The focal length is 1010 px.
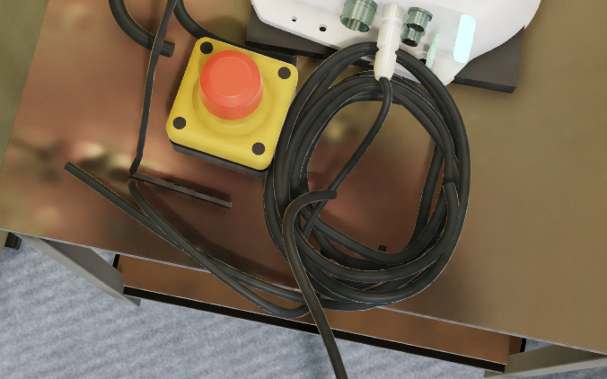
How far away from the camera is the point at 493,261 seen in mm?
736

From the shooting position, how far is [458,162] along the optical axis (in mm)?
717

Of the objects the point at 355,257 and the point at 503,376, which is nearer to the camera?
the point at 355,257

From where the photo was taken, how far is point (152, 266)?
115.8cm

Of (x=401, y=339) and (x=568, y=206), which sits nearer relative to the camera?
(x=568, y=206)

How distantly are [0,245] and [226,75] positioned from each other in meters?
0.721

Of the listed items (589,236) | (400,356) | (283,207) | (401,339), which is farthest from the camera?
(400,356)

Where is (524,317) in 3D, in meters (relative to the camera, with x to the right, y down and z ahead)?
(0.160, 0.092, 0.729)

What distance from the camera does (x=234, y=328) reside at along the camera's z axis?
1296 millimetres

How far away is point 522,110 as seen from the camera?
0.759 m

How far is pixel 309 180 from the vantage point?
742mm

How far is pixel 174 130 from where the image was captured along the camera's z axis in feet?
2.252

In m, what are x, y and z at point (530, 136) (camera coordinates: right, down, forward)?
(0.169, -0.040, 0.755)

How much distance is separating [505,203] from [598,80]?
0.121 m

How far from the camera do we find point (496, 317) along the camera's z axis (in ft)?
2.388

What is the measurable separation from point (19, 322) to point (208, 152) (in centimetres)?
69.1

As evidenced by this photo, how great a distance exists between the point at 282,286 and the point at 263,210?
0.183 ft

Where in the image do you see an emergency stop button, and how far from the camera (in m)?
[213,123], 0.679 m
